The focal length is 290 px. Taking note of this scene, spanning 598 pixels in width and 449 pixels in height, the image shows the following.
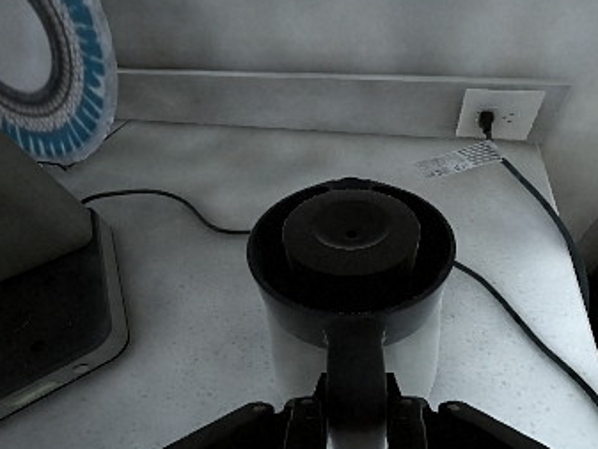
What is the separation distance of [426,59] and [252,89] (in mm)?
332

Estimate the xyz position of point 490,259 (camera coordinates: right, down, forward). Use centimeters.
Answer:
(25.7, 4.6, 33.6)

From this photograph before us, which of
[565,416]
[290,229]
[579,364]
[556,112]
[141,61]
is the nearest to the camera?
[290,229]

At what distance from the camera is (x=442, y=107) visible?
1.618 ft

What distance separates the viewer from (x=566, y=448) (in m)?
0.197

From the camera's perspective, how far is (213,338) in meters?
0.365

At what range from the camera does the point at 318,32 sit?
52.1 centimetres

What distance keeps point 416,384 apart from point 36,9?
2.617 ft

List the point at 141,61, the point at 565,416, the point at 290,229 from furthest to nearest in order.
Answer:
1. the point at 141,61
2. the point at 565,416
3. the point at 290,229

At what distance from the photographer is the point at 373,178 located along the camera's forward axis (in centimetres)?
49.5

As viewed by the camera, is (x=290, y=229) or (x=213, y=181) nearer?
(x=290, y=229)

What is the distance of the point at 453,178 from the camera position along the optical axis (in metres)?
0.452

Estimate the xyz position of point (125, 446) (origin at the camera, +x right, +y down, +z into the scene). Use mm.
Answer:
(-156, 214, 310)

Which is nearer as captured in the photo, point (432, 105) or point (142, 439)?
point (142, 439)

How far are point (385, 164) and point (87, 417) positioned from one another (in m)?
0.512

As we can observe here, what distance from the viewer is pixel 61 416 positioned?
34.9 cm

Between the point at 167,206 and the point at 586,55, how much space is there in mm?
705

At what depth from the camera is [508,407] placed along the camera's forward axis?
0.754 ft

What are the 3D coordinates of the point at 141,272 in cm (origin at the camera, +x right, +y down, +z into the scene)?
(-20.4, 7.0, 46.5)

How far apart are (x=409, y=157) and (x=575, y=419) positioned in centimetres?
43.4

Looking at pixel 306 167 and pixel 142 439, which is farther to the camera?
pixel 306 167

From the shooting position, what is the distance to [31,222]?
419 mm

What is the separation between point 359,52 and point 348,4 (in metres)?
0.067
